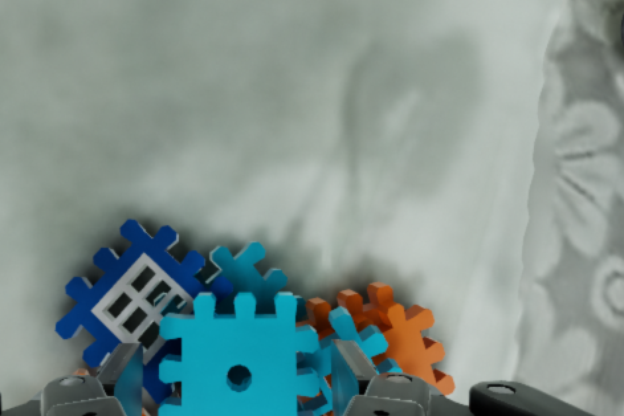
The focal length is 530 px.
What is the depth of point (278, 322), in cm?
16.0
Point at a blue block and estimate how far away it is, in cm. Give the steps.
Position in the image: (94, 306)
Edge pixels: (83, 352), (176, 259)
Apparent span = √((176 - 83)² + (352 - 259)²) = 132 px
Physical span ≈ 4.0 cm
Distance = focal length · physical span / apparent span = 530 · 4.0 / 132 = 16.1 cm
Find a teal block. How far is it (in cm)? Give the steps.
Position in the image: (266, 392)
Edge pixels: (159, 365), (311, 367)
Apparent span = √((311 - 159)² + (367 - 365)²) = 152 px
Physical span ≈ 4.7 cm
Distance = focal length · physical span / apparent span = 530 · 4.7 / 152 = 16.4 cm
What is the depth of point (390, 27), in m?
0.22
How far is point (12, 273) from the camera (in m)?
0.17
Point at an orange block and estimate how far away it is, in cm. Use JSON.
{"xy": [378, 290], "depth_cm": 18.7}
